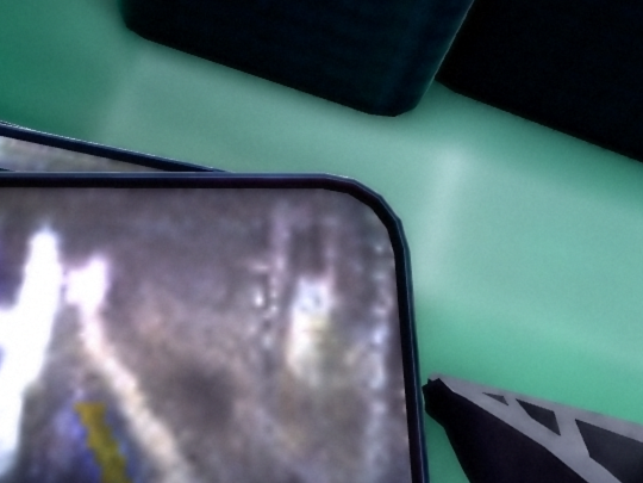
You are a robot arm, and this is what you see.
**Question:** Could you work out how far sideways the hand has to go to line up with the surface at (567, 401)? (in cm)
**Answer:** Taken left-right from the claw, the surface at (567, 401) is located 7.4 centimetres right.

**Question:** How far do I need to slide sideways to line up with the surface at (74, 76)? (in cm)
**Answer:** The off-center distance of the surface at (74, 76) from the gripper centerline is 3.0 centimetres left.

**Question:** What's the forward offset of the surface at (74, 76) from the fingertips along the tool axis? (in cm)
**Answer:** The fingertips would come level with the surface at (74, 76) after a forward move of 6.3 centimetres.

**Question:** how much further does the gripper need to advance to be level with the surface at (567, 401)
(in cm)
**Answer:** The gripper's remaining advance to be level with the surface at (567, 401) is 1.9 centimetres.

